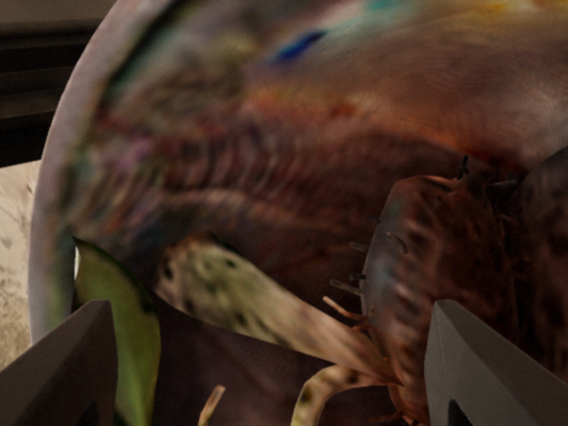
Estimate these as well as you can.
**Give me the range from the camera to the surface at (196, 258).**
17.3 centimeters.

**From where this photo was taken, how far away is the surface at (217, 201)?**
17.2 centimeters.

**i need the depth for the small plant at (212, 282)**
17.4 centimeters.

